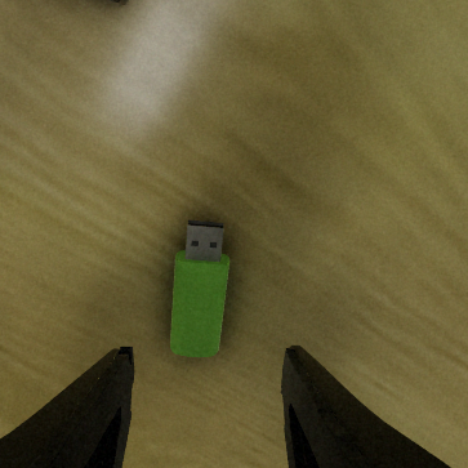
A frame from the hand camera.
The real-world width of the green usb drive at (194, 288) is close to 18 millimeters.
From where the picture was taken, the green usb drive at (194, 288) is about 120 millimeters away.
